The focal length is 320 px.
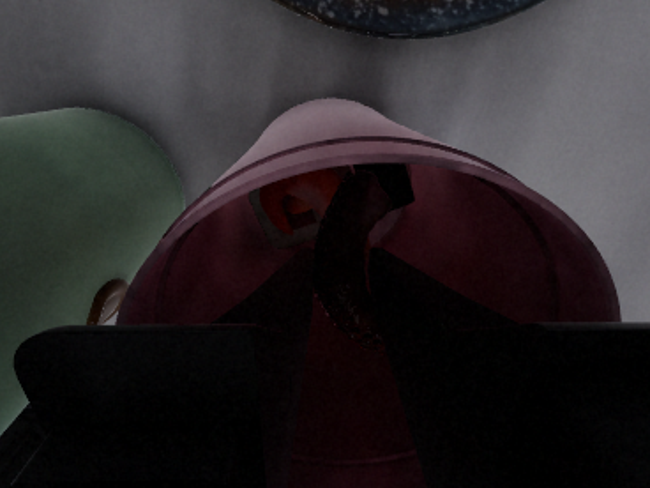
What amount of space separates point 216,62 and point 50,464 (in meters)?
0.189

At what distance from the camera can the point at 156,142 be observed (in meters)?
0.194

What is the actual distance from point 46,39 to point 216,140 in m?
0.101

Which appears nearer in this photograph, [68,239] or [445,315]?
[445,315]

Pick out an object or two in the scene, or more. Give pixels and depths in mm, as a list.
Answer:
- dark red curved food (336,262): 105 mm

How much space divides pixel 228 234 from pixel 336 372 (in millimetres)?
76

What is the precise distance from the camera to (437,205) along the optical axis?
0.519ft

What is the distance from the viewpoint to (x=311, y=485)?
0.101 metres

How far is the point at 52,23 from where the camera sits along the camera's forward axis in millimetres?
164

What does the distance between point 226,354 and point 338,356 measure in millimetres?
115

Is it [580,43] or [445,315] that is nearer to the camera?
[445,315]

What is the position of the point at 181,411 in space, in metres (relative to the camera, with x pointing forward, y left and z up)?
(0.043, 0.019, -0.021)

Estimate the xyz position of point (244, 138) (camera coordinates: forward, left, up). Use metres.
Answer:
(0.195, 0.050, 0.066)

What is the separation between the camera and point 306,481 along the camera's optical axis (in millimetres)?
102

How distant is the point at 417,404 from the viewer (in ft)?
0.253

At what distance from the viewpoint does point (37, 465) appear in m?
0.039

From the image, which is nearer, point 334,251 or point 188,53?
point 334,251

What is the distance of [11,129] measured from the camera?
4.94 inches
